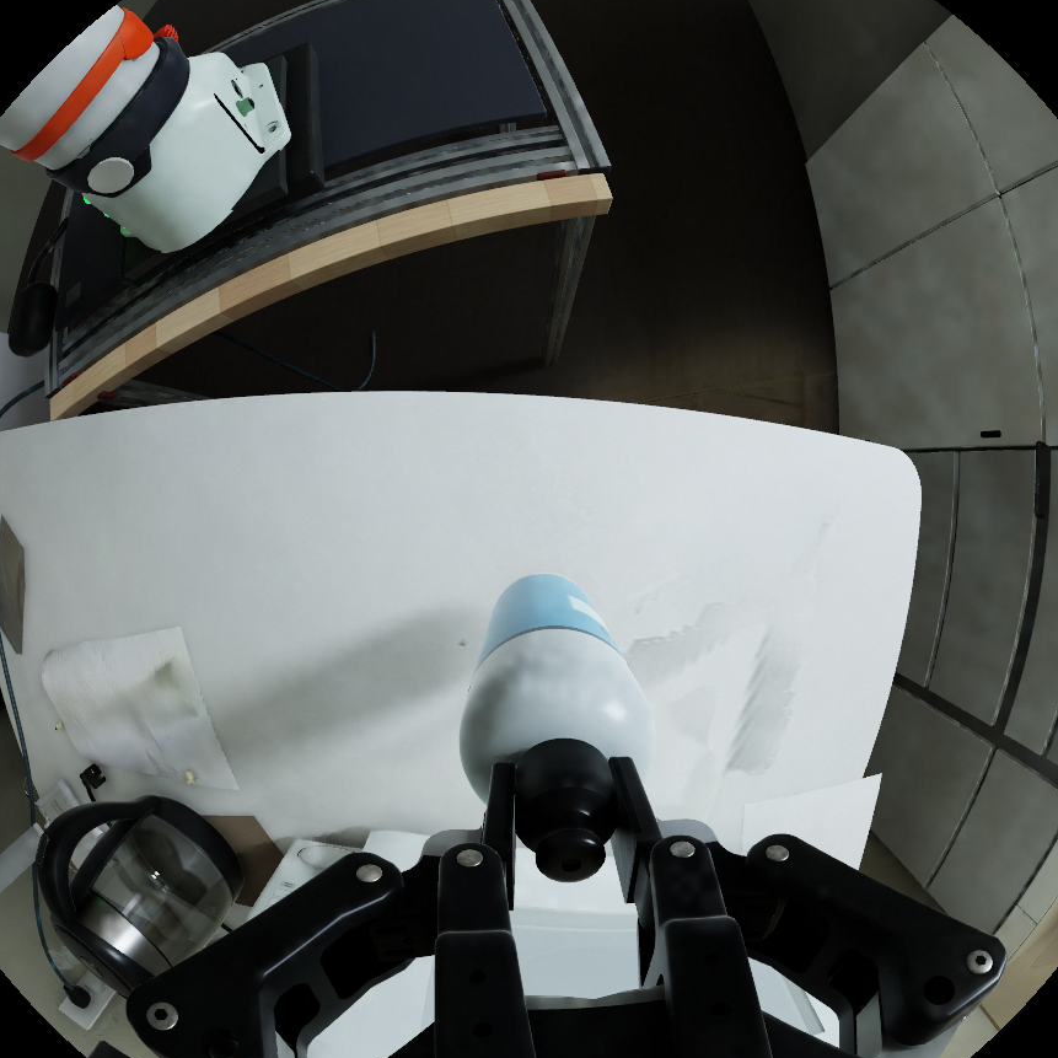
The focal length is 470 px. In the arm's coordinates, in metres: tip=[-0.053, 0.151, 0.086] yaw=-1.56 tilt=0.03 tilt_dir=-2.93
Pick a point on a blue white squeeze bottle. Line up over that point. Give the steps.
Blue white squeeze bottle: at (546, 689)
Going straight down, the gripper lands at: (541, 615)
Gap right in the picture ≈ -0.005 m
Gap up in the picture ≈ 0.027 m (measured parallel to the ground, though from here the point appears below the landing spot)
Picture right, in the arm's axes = (cos(yaw), sin(yaw)) = (cos(-1.56), sin(-1.56)) = (0.011, -1.000)
Picture up, in the arm's axes = (-sin(yaw), cos(yaw)) = (1.000, 0.011)
Move = gap right × picture right + gap up × picture up = -0.005 × (0.011, -1.000) + 0.027 × (1.000, 0.011) = (0.027, 0.005) m
Goal = tip + move = (-0.053, 0.151) + (0.027, 0.005) = (-0.026, 0.156) m
Length of the move = √(0.027² + 0.005²) = 0.027 m
Lined up before the move (within 0.02 m)? 0.027 ≥ 0.02, so no
